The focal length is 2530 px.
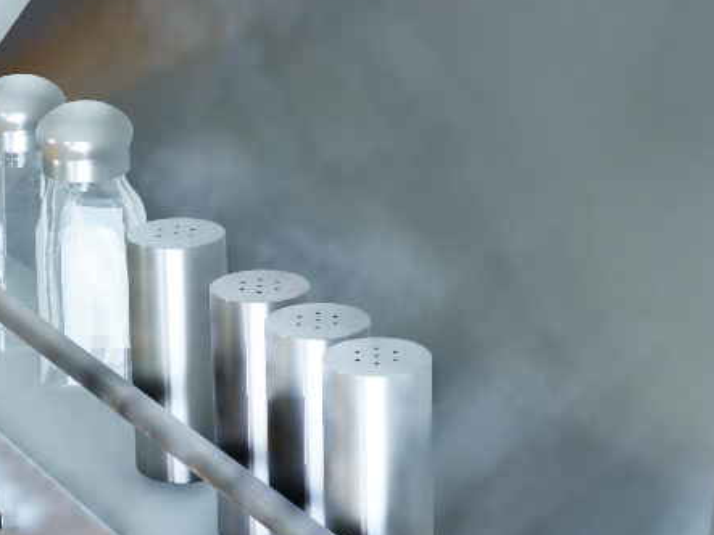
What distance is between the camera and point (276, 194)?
90.2cm

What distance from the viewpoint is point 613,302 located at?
0.743 m

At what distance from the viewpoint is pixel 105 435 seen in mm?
858

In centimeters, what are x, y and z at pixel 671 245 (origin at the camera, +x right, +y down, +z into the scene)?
(9.0, -0.6, 73.2)

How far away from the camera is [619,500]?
71.4cm

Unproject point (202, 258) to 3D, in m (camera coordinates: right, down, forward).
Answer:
(-0.049, -0.003, 0.796)

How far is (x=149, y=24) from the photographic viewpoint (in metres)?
1.016

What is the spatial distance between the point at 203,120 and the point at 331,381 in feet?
0.929

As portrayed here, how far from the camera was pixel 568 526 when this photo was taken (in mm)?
726

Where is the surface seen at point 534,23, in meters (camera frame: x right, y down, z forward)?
(0.057, -0.079, 0.817)

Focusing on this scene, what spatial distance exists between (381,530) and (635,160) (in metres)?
0.141

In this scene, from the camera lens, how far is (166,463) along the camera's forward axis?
0.816 m

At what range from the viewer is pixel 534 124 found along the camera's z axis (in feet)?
2.623

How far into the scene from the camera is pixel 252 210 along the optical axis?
910 millimetres

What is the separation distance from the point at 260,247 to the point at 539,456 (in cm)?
18.7
